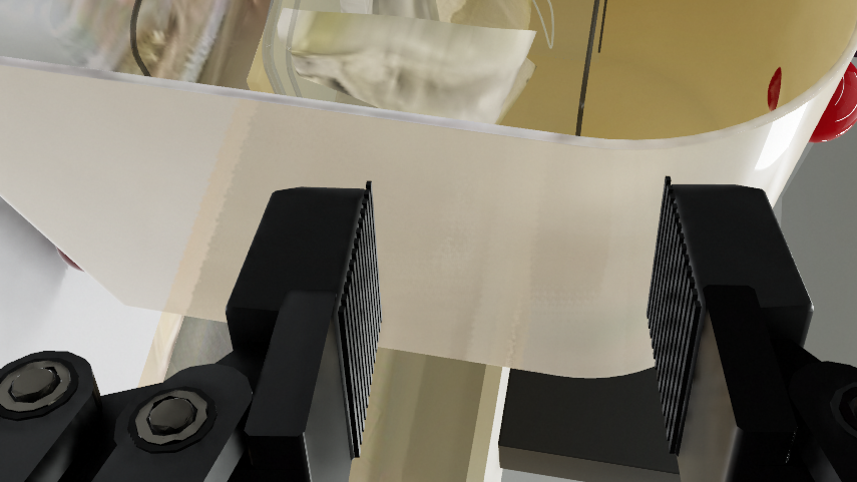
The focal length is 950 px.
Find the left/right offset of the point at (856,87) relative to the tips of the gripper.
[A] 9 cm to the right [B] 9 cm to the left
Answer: A
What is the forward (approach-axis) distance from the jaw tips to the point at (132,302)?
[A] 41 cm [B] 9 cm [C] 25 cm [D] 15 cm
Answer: D
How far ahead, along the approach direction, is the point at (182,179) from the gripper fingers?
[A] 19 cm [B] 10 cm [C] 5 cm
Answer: B
